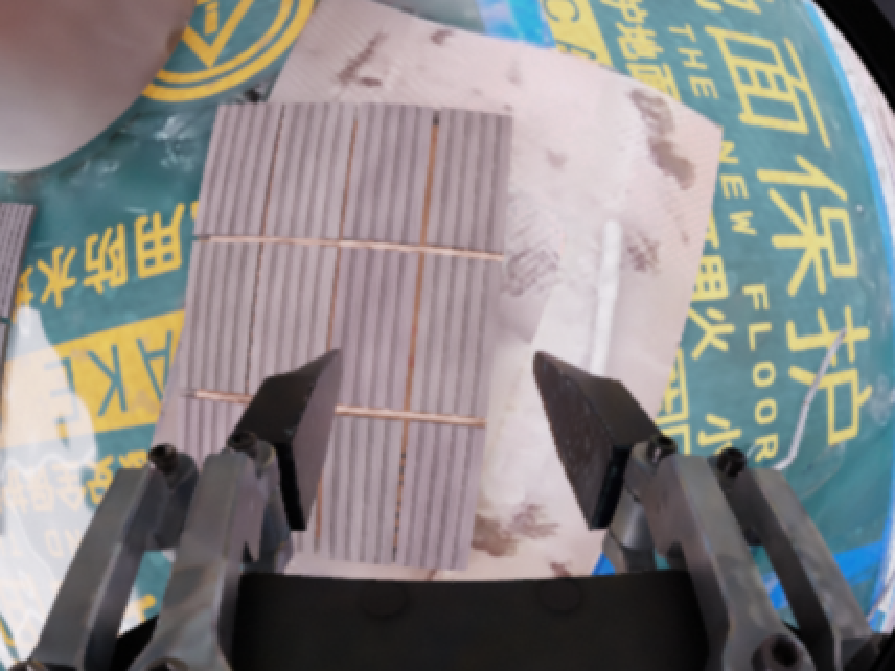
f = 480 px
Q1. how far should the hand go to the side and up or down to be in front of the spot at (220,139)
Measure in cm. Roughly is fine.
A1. Left: 14 centimetres / up: 8 centimetres.

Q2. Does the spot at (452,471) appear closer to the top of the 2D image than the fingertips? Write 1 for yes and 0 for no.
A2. 0.

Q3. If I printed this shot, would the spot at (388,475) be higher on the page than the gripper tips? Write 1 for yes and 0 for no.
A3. 0.

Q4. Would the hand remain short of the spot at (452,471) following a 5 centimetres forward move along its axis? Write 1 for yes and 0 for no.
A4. 1

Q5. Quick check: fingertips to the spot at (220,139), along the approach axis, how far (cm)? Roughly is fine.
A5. Approx. 19 centimetres.

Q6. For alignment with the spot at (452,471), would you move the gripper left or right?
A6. Right.

